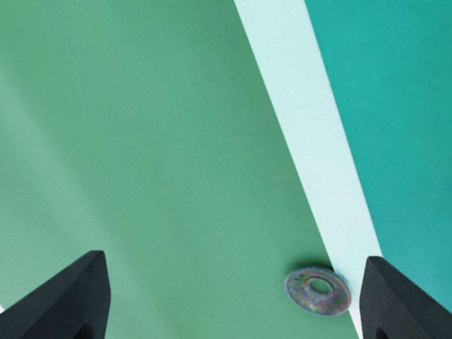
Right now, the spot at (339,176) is 6 inches from the gripper tips.
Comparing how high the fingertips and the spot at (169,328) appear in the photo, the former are higher.
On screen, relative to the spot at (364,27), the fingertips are lower.
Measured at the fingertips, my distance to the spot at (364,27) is 6 inches.
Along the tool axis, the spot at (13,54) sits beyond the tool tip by 8 inches.
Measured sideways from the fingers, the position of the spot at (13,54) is 5 inches left.
